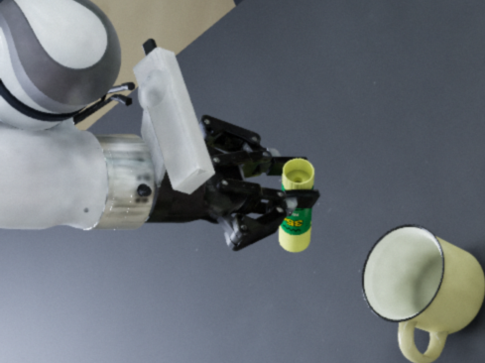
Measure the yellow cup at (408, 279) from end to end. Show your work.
Actual size ≈ 11.8 cm
Edge pixels: (372, 245), (462, 328)
Size in pixels = √((462 − 372)² + (328 − 245)²) = 122 px
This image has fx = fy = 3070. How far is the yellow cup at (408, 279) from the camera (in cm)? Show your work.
Depth = focal length × actual size ÷ size in pixels = 3070 × 11.8 ÷ 122 = 296.9 cm
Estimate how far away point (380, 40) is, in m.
3.121
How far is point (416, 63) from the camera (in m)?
3.090
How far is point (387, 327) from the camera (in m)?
3.040
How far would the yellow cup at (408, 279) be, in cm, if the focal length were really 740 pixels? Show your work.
Depth = focal length × actual size ÷ size in pixels = 740 × 11.8 ÷ 122 = 71.6 cm
